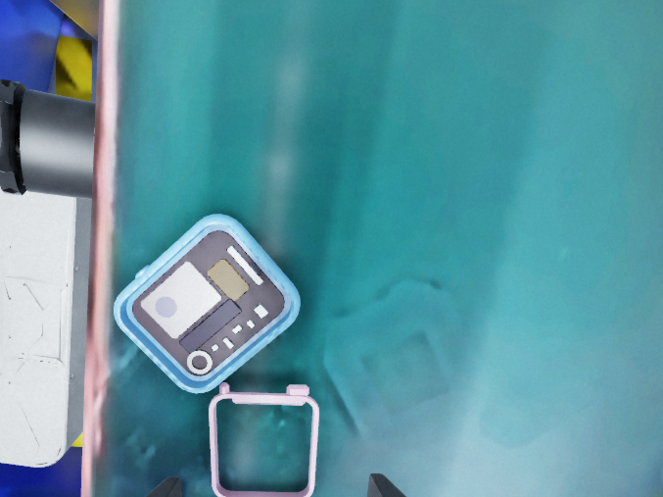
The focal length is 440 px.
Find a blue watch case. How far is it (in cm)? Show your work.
Pixel: (176, 312)
Endpoints: (146, 355), (267, 254)
Apparent span = sqrt((267 - 146)^2 + (355 - 254)^2) = 158 px
Real span ≈ 4.6 cm
Depth = focal length * real span / apparent span = 440 * 4.6 / 158 = 12.8 cm
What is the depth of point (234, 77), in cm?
11.9
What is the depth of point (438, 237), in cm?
13.1
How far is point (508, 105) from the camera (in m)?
0.122
